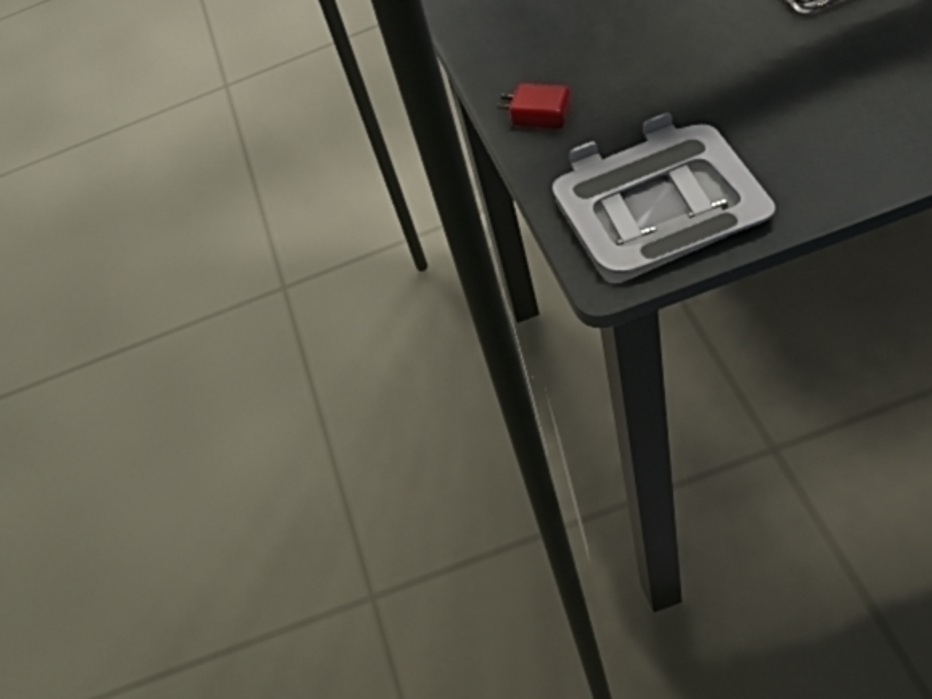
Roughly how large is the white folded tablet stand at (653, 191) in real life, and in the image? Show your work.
Actual size: about 14.4 cm
Edge pixels: (572, 226), (737, 156)
Size in pixels = sqrt((737 - 572)^2 + (226 - 156)^2) = 179 px
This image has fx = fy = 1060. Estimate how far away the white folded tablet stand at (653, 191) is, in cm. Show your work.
Depth = focal length * actual size / size in pixels = 1060 * 14.4 / 179 = 85.3 cm
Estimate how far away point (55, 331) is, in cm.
200.0
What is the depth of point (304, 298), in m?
1.88
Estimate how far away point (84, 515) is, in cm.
172.8
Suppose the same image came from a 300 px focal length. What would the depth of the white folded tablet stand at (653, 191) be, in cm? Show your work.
Depth = focal length * actual size / size in pixels = 300 * 14.4 / 179 = 24.1 cm
